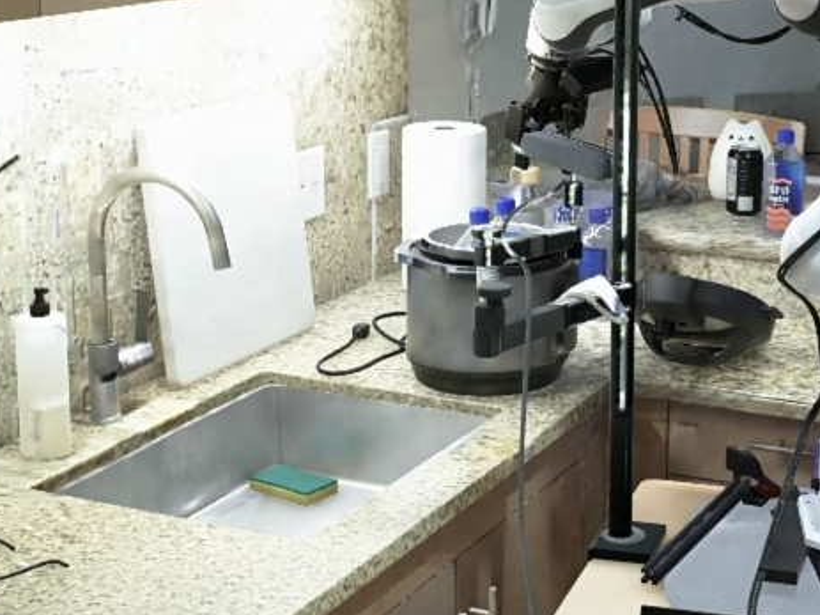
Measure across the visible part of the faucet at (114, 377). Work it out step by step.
Actual span ≈ 11.0 cm
Endpoints: (113, 338), (117, 419)
Apparent span = √((117 − 113)² + (419 − 338)²) = 81 px
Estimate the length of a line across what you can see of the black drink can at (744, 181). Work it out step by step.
Actual span ≈ 12.9 cm
Endpoints: (744, 144), (744, 215)
Apparent span = 215 − 144 = 71 px
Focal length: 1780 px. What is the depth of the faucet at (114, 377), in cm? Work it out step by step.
Depth = focal length × actual span ÷ apparent span = 1780 × 11.0 ÷ 81 = 241.7 cm
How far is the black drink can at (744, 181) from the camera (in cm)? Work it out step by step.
Depth = focal length × actual span ÷ apparent span = 1780 × 12.9 ÷ 71 = 323.4 cm
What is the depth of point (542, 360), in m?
2.515
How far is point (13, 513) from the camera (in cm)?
205.8
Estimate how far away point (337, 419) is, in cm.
258.3
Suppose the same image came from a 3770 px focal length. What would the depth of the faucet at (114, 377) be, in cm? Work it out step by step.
Depth = focal length × actual span ÷ apparent span = 3770 × 11.0 ÷ 81 = 512.0 cm
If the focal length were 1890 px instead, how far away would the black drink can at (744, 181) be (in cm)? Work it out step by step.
Depth = focal length × actual span ÷ apparent span = 1890 × 12.9 ÷ 71 = 343.4 cm
